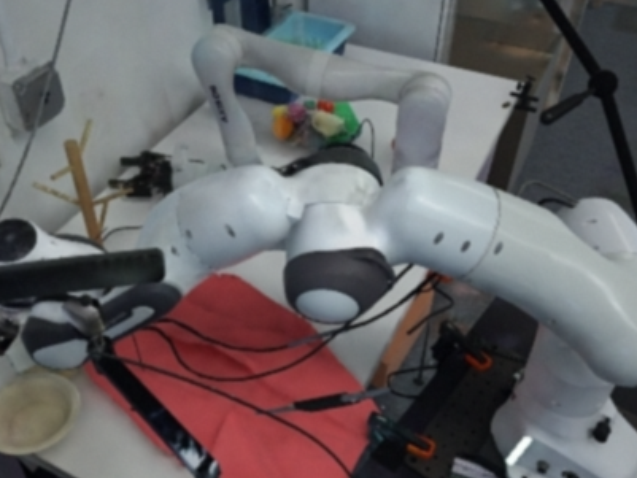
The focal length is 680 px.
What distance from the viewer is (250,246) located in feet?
2.453

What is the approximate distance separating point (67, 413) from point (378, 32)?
154.3cm

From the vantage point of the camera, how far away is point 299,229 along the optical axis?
2.449ft

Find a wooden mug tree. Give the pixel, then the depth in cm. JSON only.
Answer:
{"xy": [94, 229], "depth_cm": 122.9}

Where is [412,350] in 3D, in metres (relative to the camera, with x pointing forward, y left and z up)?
(2.189, -0.300, -0.357)

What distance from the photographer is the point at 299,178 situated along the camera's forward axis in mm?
782

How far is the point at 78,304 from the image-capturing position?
2.168ft

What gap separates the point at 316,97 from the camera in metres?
1.330

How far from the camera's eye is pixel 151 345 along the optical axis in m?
1.225

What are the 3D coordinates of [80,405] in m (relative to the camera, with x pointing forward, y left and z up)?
(1.136, 0.409, -0.286)

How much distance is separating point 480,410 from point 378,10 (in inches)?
55.29

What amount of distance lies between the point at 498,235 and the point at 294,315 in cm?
64.4

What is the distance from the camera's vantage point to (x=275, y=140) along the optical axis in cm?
175.3

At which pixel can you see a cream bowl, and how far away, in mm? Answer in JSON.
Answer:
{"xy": [30, 415], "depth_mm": 1117}

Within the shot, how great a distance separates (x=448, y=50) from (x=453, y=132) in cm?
42.0

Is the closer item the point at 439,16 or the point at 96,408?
the point at 96,408

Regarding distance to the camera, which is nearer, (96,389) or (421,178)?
(421,178)

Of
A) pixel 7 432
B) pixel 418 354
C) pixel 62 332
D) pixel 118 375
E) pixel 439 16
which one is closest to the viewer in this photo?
pixel 118 375

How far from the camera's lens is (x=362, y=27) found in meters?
2.188
